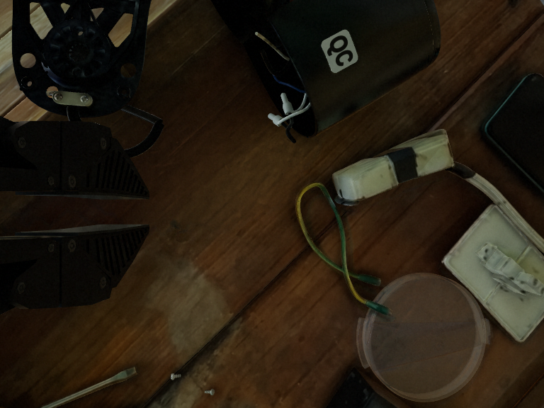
- If I want the jaws centered on the clear plastic lid vertically in the wrist view, how far up or down do I go? Roughly is fine.
- down by 12 cm
- Distance from the jaw tips to the clear plastic lid along the approach axis? Roughly is fine.
- 13 cm
- How much further along its pointing direction must the tool tip go to reach the level of the cream taped box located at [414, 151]? Roughly is fine.
- 10 cm
- You're looking through the wrist camera. How would you move to aim straight at the cream switch plate located at [491, 269]? Roughly is fine.
- right by 27 cm, down by 5 cm
- The gripper needs to line up with the white extension cord located at [490, 188]; what side-to-side move does that take? Roughly is fine.
- right by 27 cm
- How far must the arm move sideways so the gripper is aligned with the clear plastic lid? Roughly is fine.
- right by 20 cm
- Estimate the camera's range to the white extension cord located at [490, 188]. Roughly is fine.
- 34 cm
- Quick one: lateral offset from the jaws to the cream taped box? Roughly is fine.
- right by 19 cm
